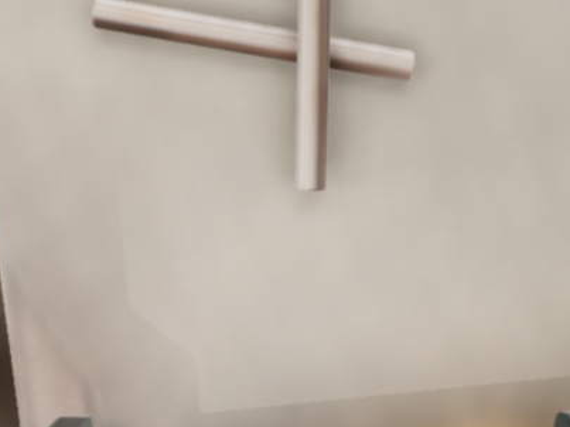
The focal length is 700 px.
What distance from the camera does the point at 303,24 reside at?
10.14 inches

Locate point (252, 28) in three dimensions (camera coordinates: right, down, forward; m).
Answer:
(-0.013, -0.071, 0.266)

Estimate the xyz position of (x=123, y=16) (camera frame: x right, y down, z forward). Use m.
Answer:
(-0.061, -0.075, 0.263)

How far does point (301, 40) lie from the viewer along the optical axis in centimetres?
25.9

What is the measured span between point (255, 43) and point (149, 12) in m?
0.04

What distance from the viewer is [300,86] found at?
262 millimetres

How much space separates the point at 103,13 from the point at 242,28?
53 millimetres

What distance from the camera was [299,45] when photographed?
26.1 cm

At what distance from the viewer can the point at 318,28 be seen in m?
0.26

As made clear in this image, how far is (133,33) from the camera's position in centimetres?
26.8

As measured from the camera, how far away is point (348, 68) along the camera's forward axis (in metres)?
0.27

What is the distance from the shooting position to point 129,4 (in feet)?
0.87

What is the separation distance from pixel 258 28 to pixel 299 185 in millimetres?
62

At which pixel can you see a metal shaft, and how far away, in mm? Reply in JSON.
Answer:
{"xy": [316, 40], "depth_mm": 257}

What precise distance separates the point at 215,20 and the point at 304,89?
44 millimetres
